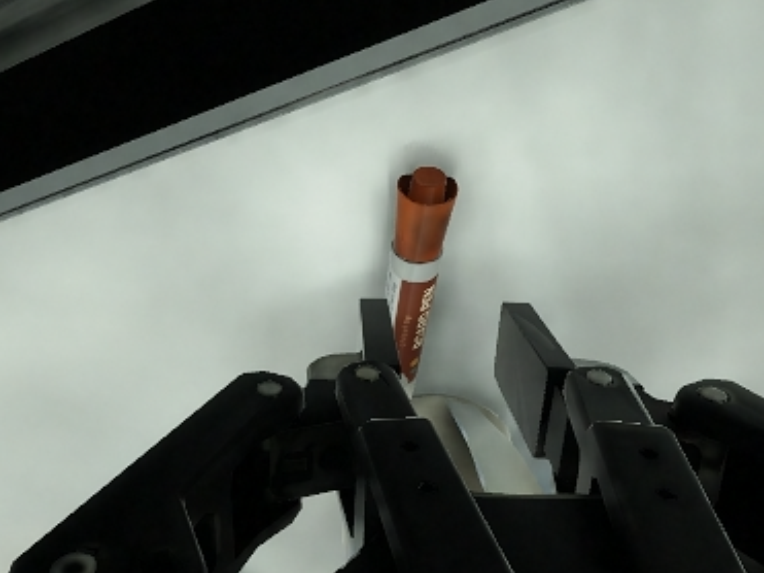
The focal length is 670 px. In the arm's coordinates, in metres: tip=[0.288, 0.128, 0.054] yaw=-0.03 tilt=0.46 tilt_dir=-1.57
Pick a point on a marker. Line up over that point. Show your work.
Marker: at (431, 186)
Spot straight below the gripper: (422, 216)
Offset right in the picture ≈ 0.003 m
Offset up in the picture ≈ 0.009 m
Picture right, in the arm's axes = (cos(yaw), sin(yaw)) = (cos(-0.03), sin(-0.03)) = (1.000, -0.030)
Picture up, in the arm's axes = (-sin(yaw), cos(yaw)) = (0.030, 1.000)
Move = offset right · picture right + offset up · picture up = 0.003 · (1.000, -0.030) + 0.009 · (0.030, 1.000) = (0.003, 0.009) m
New position = tip + move = (0.288, 0.128) + (0.003, 0.009) = (0.291, 0.137) m
Length of the move = √(0.003² + 0.009²) = 0.009 m
Already lined up (within 0.02 m)? 0.009 < 0.02, so yes
